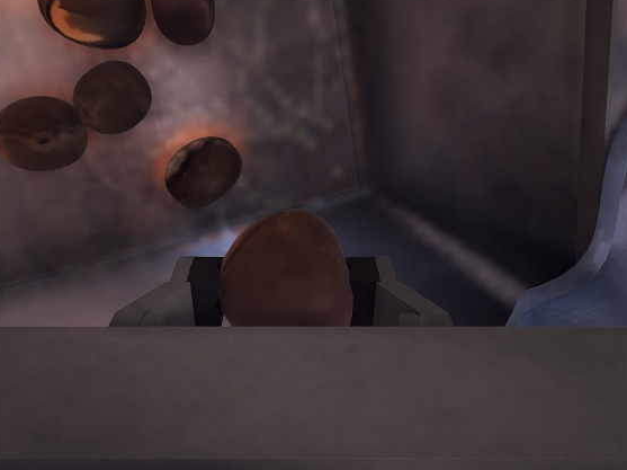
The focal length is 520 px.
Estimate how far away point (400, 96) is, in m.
0.307
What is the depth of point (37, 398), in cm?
10.4
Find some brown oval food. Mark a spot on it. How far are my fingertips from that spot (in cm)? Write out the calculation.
Where the fingertips would meet: at (285, 271), depth ≈ 17.7 cm
Brown oval food: at (44, 120), depth ≈ 28.3 cm
Ahead = object depth - fingertip depth = 28.3 - 17.7 = 10.6 cm
Right of the fingertips ≈ -13.4 cm
Down from the fingertips ≈ -7.3 cm
Total distance = √(ahead² + right² + down²) = √(10.6² + (-13.4)² + (-7.3)²) = 18.6 cm
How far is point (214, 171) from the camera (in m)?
0.316
